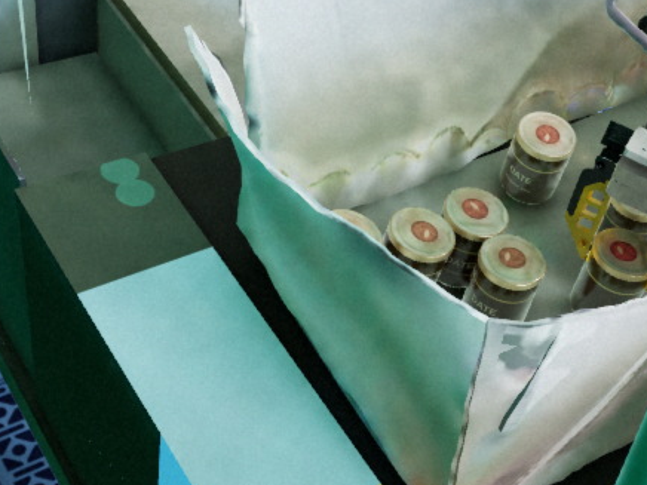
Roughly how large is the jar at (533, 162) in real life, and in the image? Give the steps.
Physical size ≈ 7.5 cm
Edges: (517, 199), (555, 115)
Apparent size = √((555 − 517)² + (199 − 115)²) = 92 px
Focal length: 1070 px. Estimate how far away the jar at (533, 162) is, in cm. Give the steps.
Distance from the camera = focal length × physical size ÷ apparent size = 1070 × 7.5 ÷ 92 = 87.2 cm
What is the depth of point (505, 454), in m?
0.604
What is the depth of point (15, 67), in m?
1.049
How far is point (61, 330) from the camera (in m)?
0.804
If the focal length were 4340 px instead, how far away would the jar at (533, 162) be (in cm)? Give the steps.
Distance from the camera = focal length × physical size ÷ apparent size = 4340 × 7.5 ÷ 92 = 353.8 cm
